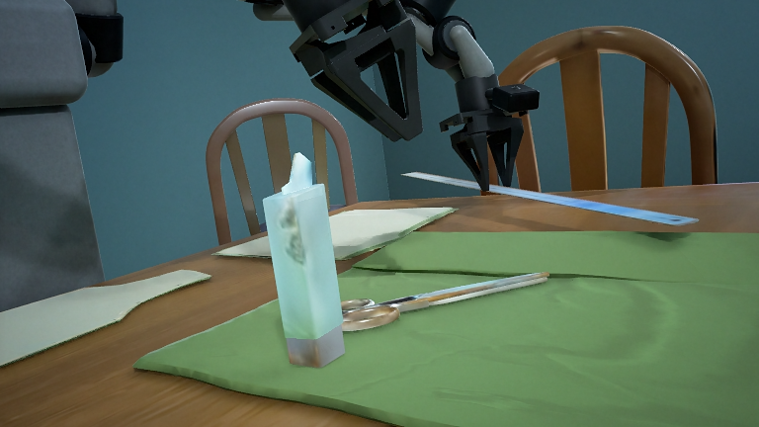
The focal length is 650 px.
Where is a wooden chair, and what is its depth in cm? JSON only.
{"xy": [641, 43], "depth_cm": 105.2}
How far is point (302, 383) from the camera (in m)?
0.383
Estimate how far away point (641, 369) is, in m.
0.340
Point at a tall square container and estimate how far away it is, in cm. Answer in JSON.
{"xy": [327, 345], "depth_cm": 40.7}
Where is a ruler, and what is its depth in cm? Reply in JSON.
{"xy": [609, 208], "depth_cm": 65.0}
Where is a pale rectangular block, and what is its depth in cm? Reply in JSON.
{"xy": [304, 268], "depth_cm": 39.2}
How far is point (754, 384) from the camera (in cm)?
30.6
